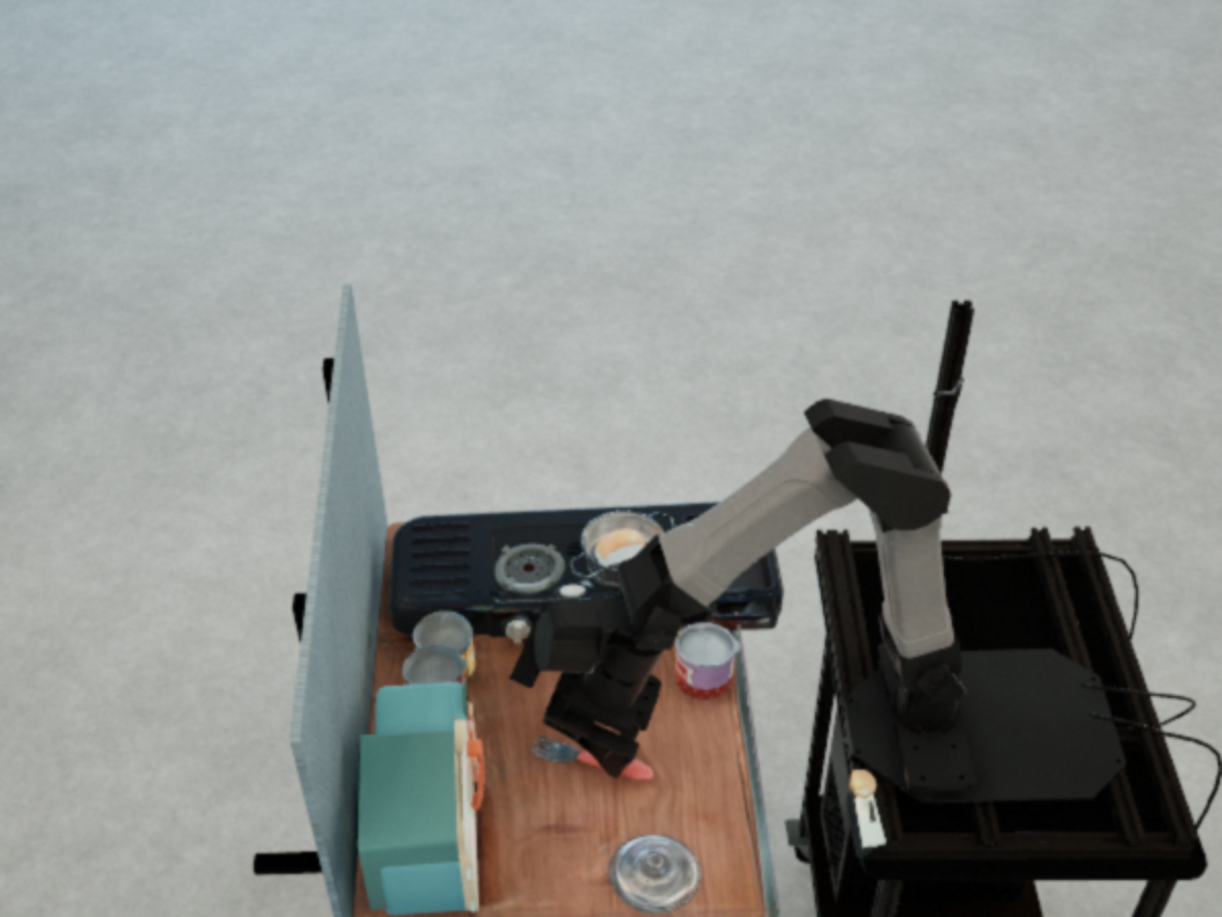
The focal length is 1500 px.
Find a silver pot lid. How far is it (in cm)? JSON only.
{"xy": [662, 887], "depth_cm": 148.7}
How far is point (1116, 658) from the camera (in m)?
1.720
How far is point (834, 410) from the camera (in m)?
1.335
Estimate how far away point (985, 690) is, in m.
1.660
